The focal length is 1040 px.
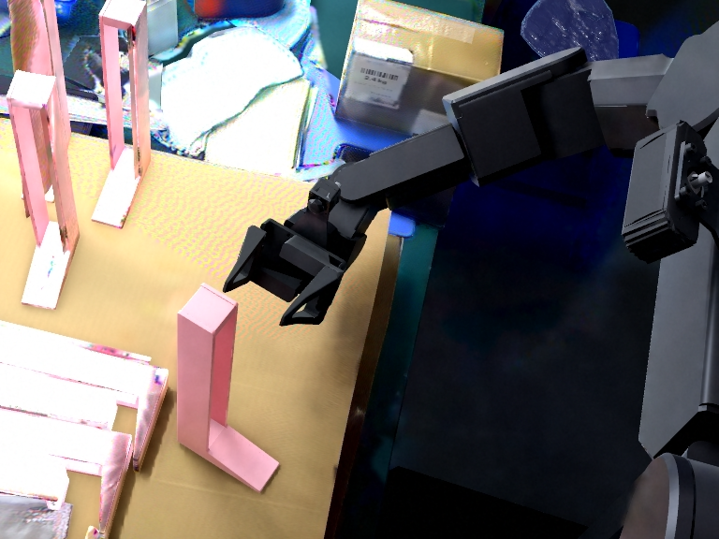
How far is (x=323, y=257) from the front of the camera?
3.586 feet

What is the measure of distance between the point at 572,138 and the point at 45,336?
62.2 centimetres

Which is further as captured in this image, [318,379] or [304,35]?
[304,35]

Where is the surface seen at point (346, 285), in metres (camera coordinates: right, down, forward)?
(-0.015, 0.020, 1.256)

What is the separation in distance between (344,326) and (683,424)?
635 mm

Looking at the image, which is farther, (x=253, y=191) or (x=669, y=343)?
(x=253, y=191)

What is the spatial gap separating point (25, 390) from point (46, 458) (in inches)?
3.15

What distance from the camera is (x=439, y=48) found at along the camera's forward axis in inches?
56.49

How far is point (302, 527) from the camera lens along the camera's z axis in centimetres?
109.5

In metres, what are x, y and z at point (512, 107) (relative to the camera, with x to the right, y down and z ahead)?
(0.169, -0.179, 1.142)

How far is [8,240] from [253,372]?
1.109ft

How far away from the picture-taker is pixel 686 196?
2.060ft

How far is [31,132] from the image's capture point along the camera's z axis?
1.096m

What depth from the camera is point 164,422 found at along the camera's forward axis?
1.141 m

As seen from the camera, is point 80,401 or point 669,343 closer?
point 669,343

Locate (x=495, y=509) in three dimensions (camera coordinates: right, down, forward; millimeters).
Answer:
(236, 416, 1792)

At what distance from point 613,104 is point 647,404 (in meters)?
0.362

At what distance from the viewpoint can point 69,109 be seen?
141.8cm

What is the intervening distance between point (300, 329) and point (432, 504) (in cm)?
67.7

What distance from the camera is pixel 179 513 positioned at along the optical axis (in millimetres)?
1088

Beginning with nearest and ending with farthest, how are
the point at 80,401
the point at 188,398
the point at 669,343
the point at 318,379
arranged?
the point at 669,343 < the point at 188,398 < the point at 80,401 < the point at 318,379

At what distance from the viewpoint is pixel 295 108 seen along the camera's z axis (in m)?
1.510

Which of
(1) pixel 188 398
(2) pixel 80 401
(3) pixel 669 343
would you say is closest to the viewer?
(3) pixel 669 343
